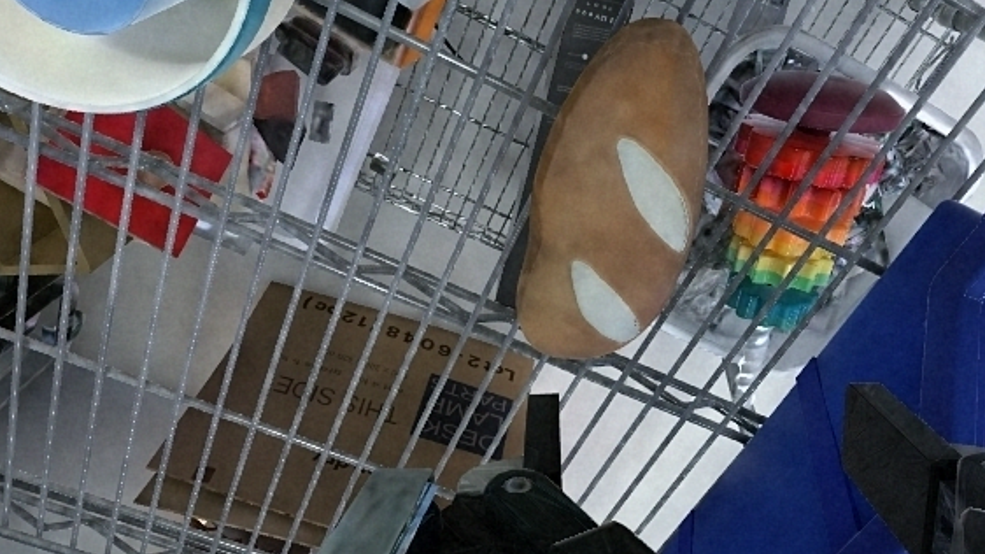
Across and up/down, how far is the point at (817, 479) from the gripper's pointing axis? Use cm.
Shift 7.0 cm to the right and 7.3 cm down.

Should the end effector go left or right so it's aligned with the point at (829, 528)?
The answer is right.

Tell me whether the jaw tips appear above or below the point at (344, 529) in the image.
The jaw tips appear above the point at (344, 529) in the image.

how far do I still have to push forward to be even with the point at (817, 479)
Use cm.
Still 9.4 cm.

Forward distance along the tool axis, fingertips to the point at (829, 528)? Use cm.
Approx. 6.8 cm.

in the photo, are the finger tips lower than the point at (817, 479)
No.

